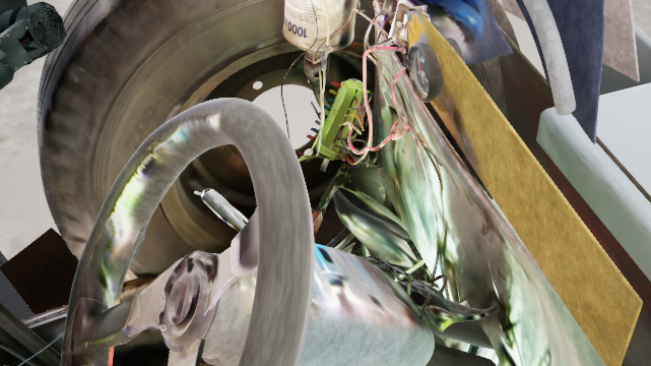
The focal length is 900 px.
**Question:** What's the distance from my viewpoint to point (87, 178) (centimeters)? Tell me briefly.
**Answer:** About 122.5 cm.

**Question:** When you look at this photo, can you tell me which of the two, the thin pinkish-red strand at (394, 81) or the grey steering wheel at (267, 276), is positioned farther away from the camera that took it? Answer in a sentence.
**Answer:** The thin pinkish-red strand is farther.

**Question:** For this image, determine the depth of point (339, 141). Give it in centimeters. Answer in a sentence.
**Answer:** It's 105.4 cm away.

